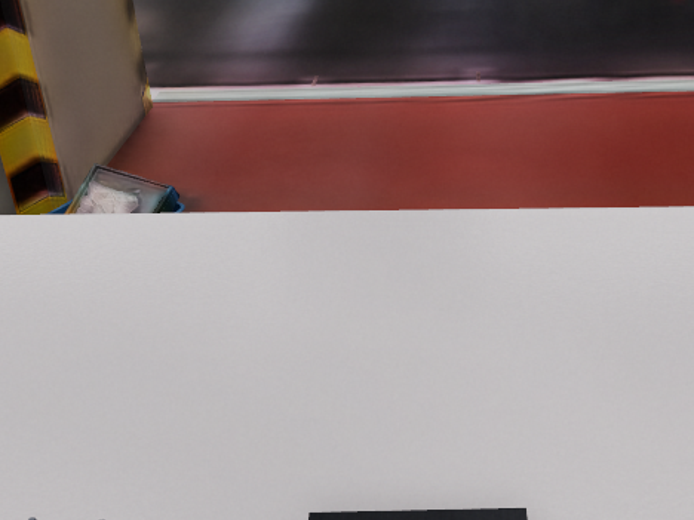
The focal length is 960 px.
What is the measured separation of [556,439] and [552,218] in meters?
0.151

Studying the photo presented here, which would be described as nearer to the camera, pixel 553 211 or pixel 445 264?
pixel 445 264

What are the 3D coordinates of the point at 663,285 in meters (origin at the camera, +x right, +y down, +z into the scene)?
(0.127, 0.010, 0.379)

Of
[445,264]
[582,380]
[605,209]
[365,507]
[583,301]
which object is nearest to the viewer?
[365,507]

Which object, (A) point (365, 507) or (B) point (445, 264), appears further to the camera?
(B) point (445, 264)

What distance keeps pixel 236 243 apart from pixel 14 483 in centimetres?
15.7

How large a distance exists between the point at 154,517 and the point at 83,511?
0.89 inches

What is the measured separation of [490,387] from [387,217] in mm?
134

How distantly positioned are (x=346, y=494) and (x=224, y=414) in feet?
0.193

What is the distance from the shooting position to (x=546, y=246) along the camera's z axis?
1.352ft

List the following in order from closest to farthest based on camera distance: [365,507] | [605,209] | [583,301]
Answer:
[365,507] → [583,301] → [605,209]

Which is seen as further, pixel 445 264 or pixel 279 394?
pixel 445 264

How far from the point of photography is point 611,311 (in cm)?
36.6

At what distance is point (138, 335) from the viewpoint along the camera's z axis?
14.77 inches

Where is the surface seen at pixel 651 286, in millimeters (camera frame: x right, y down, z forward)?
(122, 11, 379)

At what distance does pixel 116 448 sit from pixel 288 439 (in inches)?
2.21

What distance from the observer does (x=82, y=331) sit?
38.1 centimetres

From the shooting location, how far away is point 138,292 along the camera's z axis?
403 mm

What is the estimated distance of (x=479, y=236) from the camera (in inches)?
16.69

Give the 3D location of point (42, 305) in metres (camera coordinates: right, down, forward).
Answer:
(-0.123, 0.019, 0.399)

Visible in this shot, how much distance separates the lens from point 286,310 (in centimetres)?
38.3

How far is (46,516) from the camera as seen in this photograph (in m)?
0.295

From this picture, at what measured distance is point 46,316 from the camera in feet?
1.285
